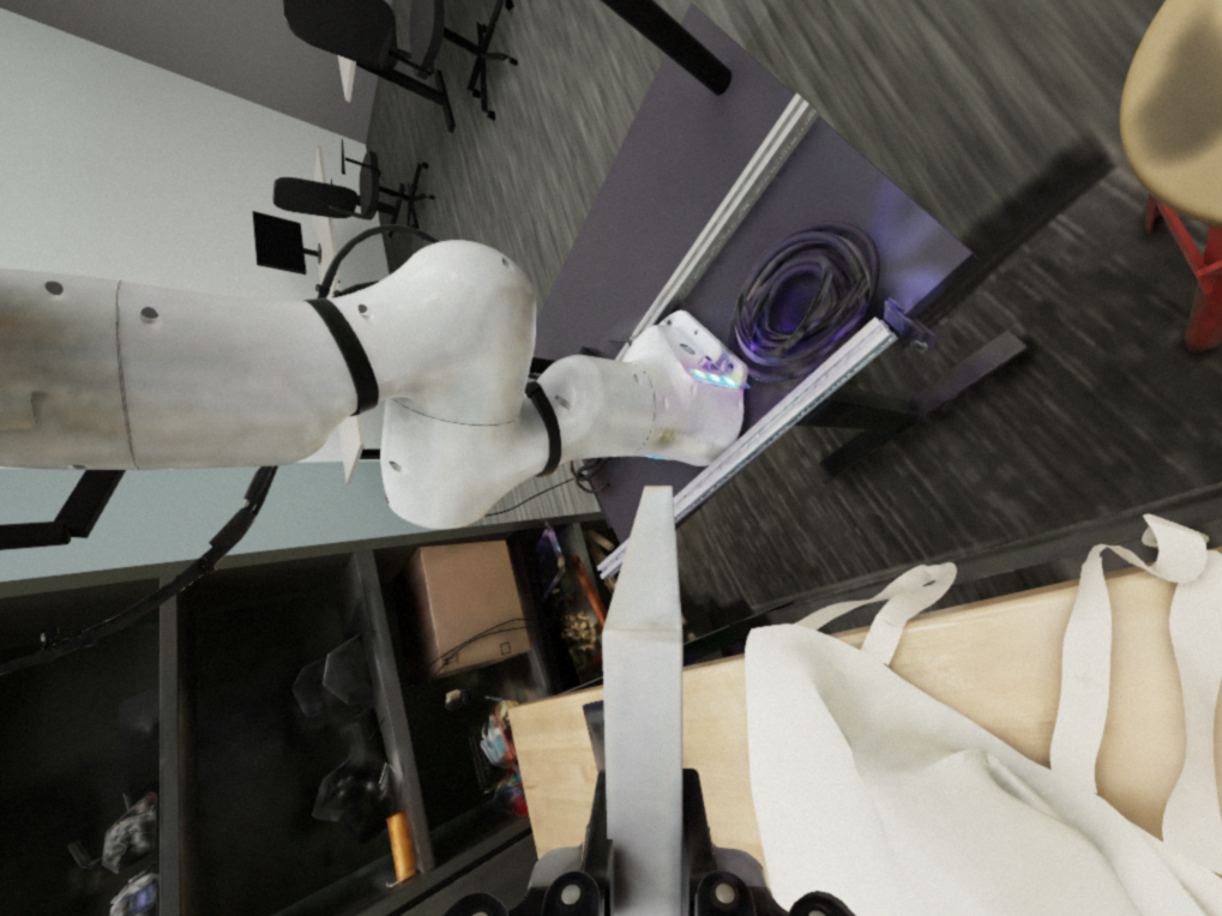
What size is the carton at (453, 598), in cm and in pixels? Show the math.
Physical size ≈ 34.6 cm
Opposite edges: (441, 545), (470, 670)
Size in pixels = √((470 - 441)² + (670 - 545)²) = 128 px
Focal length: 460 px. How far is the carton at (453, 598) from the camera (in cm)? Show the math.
Depth = focal length · physical size / size in pixels = 460 · 34.6 / 128 = 124.3 cm
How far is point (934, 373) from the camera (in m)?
1.246
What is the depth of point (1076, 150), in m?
1.021
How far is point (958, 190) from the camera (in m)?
1.187
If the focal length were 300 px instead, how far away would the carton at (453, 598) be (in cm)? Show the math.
Depth = focal length · physical size / size in pixels = 300 · 34.6 / 128 = 81.1 cm
